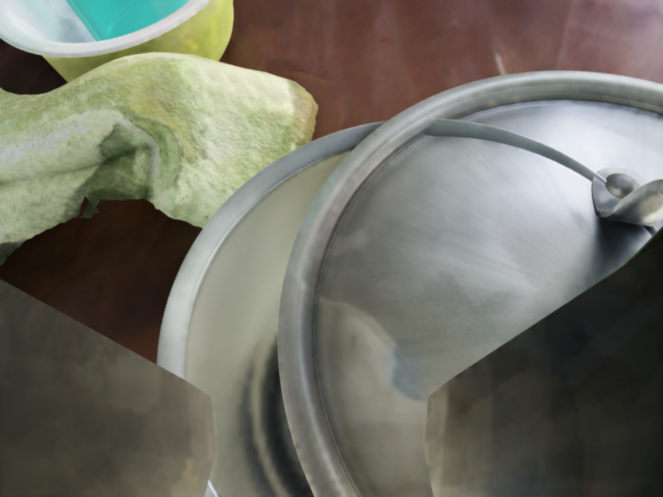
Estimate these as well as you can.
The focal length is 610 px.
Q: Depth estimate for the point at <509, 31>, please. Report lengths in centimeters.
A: Maybe 33.5 cm.
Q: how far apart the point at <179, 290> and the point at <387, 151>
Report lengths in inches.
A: Just about 3.2 in.
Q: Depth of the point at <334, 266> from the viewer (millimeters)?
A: Approximately 184 mm.
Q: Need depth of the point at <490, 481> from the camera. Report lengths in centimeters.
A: The camera is 6.5 cm from the point at <490, 481>.
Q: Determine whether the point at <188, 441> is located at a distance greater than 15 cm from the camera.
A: nope
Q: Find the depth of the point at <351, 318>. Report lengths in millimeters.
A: Its depth is about 175 mm.
